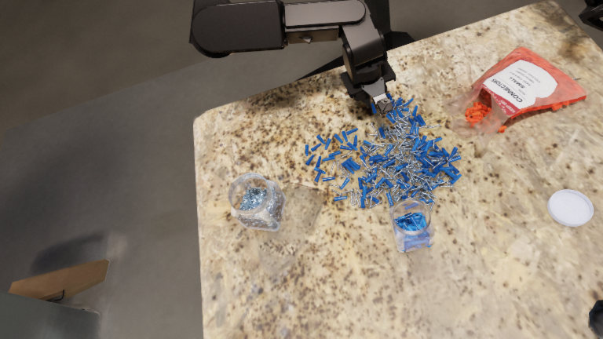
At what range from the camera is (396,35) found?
173.1 cm

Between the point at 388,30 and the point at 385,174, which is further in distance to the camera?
the point at 388,30

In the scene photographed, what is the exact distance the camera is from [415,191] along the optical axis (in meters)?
0.790

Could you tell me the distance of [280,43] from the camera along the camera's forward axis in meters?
0.710

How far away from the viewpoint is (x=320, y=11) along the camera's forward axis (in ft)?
2.336

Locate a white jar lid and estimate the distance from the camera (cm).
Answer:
(570, 213), 70.8 cm

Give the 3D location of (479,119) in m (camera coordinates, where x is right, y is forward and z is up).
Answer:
(0.379, 0.828, 0.106)

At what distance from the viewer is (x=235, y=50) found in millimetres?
720

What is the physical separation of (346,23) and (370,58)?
0.262 ft

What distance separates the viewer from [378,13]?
120.2cm

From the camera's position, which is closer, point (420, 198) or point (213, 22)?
point (213, 22)

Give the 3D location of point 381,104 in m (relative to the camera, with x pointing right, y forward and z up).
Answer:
(0.155, 0.755, 0.126)

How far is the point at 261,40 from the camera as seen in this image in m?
0.710

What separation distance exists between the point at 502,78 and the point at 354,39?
0.334 m

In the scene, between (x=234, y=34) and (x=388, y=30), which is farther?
(x=388, y=30)

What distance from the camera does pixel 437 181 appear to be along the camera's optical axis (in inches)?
31.04

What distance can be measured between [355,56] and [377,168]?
9.83 inches

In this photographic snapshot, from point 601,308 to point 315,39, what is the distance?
67.5cm

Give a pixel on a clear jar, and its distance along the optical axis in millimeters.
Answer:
(271, 207), 778 millimeters
